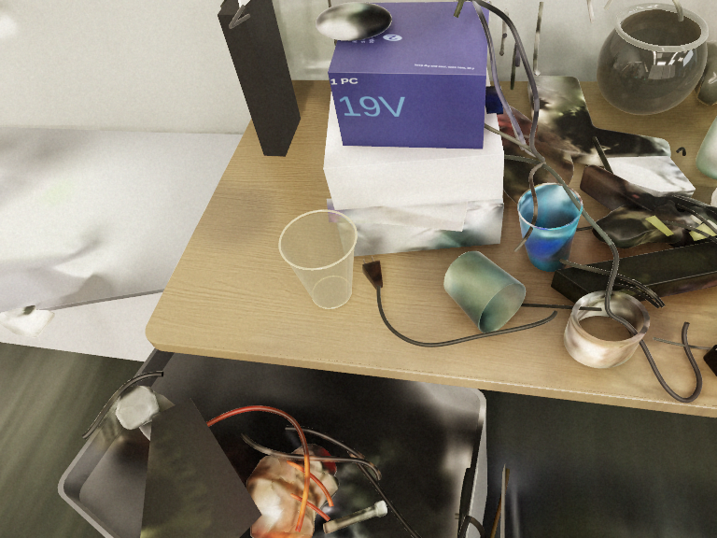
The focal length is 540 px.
So how far away from us is the flat box located at (386, 236) in this picture? Give it in inches.
=> 29.6
Let me check the distance from the dark round container located at (671, 67) to the flat box located at (386, 236). Give it in inches.
=> 19.6
Which of the dark round container located at (671, 67) and the shiny flattened ellipsoid located at (363, 21) is at the front, depth-wise?
=> shiny flattened ellipsoid
If you measured straight from the white carton located at (416, 169) to the shiny flattened ellipsoid located at (363, 21) with a ruler, what would you get? Give it in inches.
=> 7.3
